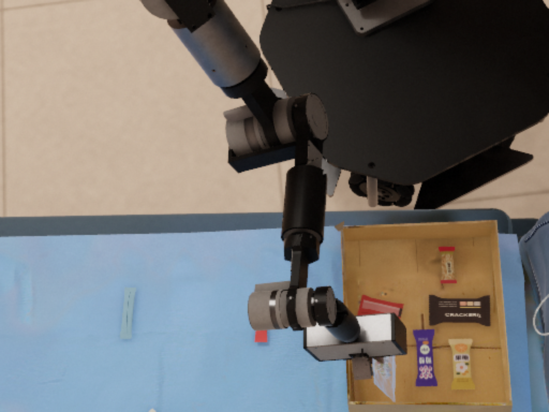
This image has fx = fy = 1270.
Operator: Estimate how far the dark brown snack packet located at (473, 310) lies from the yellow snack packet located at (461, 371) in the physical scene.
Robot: 0.11 m
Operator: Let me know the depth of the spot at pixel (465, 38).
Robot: 2.44 m
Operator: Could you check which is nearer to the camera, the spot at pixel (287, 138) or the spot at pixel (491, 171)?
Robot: The spot at pixel (287, 138)
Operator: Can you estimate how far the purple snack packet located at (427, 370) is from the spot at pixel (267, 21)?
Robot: 0.77 m
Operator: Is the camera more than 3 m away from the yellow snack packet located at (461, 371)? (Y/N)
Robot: N
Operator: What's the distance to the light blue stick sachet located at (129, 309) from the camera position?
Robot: 2.26 m
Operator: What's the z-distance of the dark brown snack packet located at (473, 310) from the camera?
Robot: 2.17 m
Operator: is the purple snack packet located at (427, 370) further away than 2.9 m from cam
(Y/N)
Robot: N
